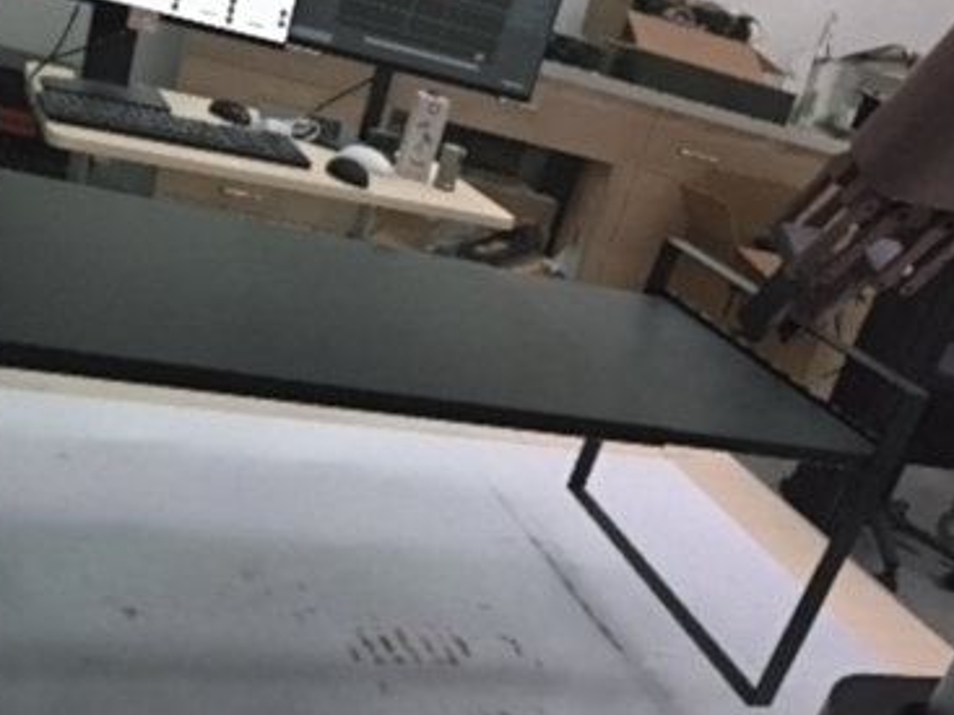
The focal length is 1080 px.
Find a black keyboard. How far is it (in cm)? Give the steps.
Position in the image: (152, 128)
Edge pixels: (39, 104), (309, 156)
Size in pixels = sqrt((309 - 39)**2 + (156 - 104)**2) = 275 px
Physical size ~ 43.3 cm
Distance = focal length * physical size / size in pixels = 1080 * 43.3 / 275 = 170.1 cm
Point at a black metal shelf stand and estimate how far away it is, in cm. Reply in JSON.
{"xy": [573, 347], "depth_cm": 52.5}
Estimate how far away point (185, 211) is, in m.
0.56
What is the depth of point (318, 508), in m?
0.69
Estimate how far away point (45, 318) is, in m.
0.38
